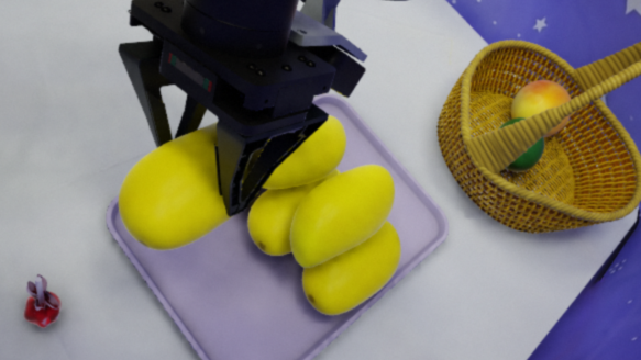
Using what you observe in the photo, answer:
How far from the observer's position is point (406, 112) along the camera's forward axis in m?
0.659

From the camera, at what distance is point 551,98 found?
643mm

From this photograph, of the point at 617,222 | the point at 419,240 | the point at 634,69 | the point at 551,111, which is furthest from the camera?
the point at 617,222

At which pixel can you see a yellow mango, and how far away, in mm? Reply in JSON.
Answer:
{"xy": [184, 171], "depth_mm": 310}

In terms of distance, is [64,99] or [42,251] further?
[64,99]

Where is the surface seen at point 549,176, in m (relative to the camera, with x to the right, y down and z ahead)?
(0.285, -0.005, 0.672)

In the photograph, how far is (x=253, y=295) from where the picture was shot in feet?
1.544

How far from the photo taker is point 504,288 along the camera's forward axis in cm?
57.8

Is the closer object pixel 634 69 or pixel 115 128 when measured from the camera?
pixel 634 69

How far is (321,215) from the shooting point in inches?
16.52

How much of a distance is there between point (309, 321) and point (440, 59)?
0.424 m

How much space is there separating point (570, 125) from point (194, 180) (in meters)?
0.575

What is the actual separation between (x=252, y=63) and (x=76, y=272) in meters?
0.266

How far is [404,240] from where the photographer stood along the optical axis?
558mm

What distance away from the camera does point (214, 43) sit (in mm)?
266

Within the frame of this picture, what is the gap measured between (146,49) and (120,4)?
1.049ft

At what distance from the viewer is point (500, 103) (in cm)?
71.3

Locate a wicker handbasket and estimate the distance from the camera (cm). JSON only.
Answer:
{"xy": [578, 198], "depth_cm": 67.9}

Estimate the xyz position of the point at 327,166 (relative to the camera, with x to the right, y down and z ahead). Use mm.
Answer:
(6, -12, 467)
